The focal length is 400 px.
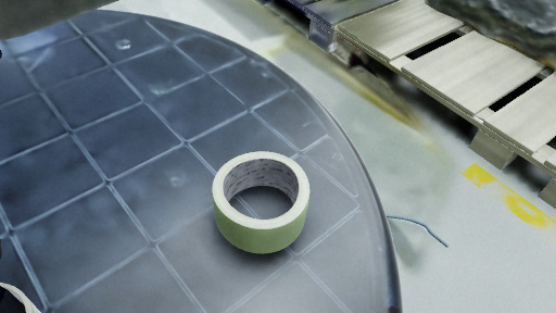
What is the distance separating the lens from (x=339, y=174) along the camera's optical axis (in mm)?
476

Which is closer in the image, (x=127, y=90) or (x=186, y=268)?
(x=186, y=268)

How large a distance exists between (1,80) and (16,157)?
0.535ft

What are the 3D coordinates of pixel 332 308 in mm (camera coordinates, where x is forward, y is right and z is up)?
(367, 51, -140)

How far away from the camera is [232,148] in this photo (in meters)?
0.496

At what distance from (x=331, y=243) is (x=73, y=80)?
1.414 ft

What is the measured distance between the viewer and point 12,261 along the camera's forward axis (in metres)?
0.381

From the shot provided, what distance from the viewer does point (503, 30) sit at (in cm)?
170.9

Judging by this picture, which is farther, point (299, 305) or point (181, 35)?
point (181, 35)

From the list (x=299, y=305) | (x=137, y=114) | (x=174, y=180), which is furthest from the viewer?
(x=137, y=114)

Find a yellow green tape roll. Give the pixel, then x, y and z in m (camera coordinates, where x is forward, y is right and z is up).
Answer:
[269,164], at (0.429, -0.009, -0.009)

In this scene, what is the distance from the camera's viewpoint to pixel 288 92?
576 mm

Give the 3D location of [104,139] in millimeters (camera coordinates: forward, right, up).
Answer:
(495, -216, 21)

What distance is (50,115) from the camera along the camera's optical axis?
0.518m

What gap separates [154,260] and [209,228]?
61 millimetres

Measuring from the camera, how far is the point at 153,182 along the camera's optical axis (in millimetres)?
454

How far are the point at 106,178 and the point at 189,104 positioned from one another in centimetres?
15.3

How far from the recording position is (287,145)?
0.505m
